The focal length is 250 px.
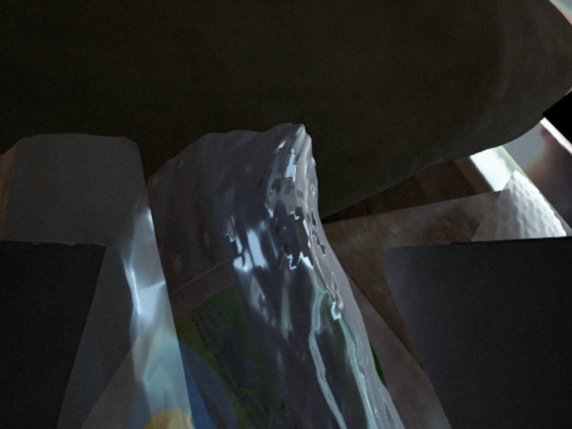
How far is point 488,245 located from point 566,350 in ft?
0.05

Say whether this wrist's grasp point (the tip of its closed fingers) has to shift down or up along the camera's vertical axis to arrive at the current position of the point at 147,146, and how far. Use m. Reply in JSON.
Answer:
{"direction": "up", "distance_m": 0.034}

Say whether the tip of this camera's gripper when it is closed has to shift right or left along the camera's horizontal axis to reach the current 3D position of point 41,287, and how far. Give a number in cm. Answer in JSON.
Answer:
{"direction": "left", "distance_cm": 4.1}

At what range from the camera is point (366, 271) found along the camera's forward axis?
173mm

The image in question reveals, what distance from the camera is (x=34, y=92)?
6.0 cm

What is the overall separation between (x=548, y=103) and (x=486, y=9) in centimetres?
16.2

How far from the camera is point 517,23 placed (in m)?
0.15

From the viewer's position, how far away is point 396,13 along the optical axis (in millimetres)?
96

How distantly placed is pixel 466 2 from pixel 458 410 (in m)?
0.17

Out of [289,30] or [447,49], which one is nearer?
[289,30]

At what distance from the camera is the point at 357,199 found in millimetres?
135

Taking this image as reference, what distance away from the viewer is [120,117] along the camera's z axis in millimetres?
67

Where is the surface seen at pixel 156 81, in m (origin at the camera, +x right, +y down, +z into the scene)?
(-0.033, -0.035, 0.067)

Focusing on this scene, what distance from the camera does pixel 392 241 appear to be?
0.19 meters

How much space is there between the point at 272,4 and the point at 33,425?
0.11m

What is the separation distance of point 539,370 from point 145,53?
9.9cm

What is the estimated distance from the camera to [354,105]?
95mm

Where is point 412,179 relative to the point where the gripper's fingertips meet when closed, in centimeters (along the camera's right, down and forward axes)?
(30.2, -9.8, 46.8)

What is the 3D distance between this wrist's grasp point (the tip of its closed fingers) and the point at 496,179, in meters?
0.46

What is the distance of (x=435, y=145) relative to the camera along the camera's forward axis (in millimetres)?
139

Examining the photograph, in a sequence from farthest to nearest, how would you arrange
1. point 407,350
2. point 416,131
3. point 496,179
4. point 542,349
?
point 496,179, point 407,350, point 416,131, point 542,349

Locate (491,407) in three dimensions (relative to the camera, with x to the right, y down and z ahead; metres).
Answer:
(0.035, 0.032, 0.039)

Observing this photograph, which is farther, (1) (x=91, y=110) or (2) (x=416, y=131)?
(2) (x=416, y=131)

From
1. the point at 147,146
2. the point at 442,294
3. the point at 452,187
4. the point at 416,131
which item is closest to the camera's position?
the point at 442,294

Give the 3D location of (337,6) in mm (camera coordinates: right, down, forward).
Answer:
(19, -72, 84)

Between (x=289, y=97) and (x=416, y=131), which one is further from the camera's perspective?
(x=416, y=131)

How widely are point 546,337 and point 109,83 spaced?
0.10 metres
